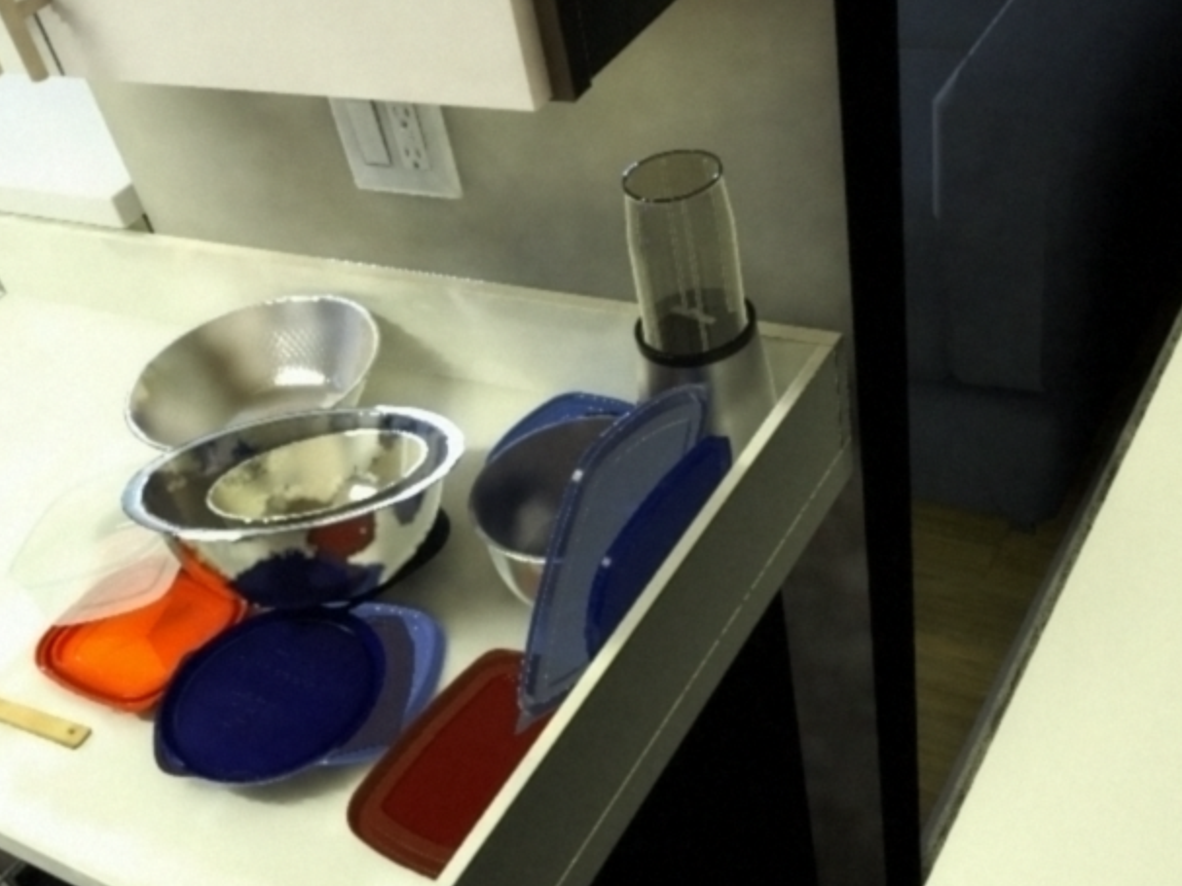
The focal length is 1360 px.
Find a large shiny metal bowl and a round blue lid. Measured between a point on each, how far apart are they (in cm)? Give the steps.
Large shiny metal bowl: at (275, 553), depth ≈ 104.1 cm
Round blue lid: at (252, 738), depth ≈ 105.7 cm
Gap across the image ≈ 14.4 cm
Depth gap = 105.7 - 104.1 = 1.6 cm
Total distance = √(gap across the image² + depth gap²) = √(14.4² + 1.6²) = 14.5 cm
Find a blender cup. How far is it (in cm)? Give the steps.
Location: (703, 298)
Opposite edges: (680, 150), (699, 365)
Size in the image = √((699 - 680)² + (365 - 150)²) = 216 px
Physical size ≈ 15.8 cm
Distance from the camera = focal length × physical size / size in the image = 1360 × 15.8 / 216 = 99.5 cm
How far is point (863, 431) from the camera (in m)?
1.214
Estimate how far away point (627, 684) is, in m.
0.952
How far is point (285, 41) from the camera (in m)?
0.775
